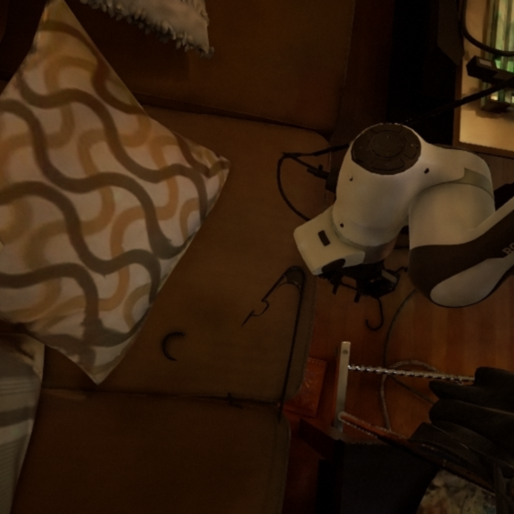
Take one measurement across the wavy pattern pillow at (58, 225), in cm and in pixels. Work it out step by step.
Real size ≈ 39.9 cm
Edges: (2, 321), (134, 97)
Size in the image = √((134 - 2)² + (321 - 97)²) = 260 px
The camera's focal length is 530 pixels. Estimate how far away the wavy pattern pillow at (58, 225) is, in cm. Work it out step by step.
Distance from the camera = focal length × real size / size in the image = 530 × 39.9 / 260 = 81.3 cm
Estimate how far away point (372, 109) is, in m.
1.663
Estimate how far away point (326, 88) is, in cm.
114.2
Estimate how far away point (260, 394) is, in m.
0.990
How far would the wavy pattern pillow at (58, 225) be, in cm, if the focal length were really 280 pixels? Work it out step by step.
Distance from the camera = focal length × real size / size in the image = 280 × 39.9 / 260 = 43.0 cm
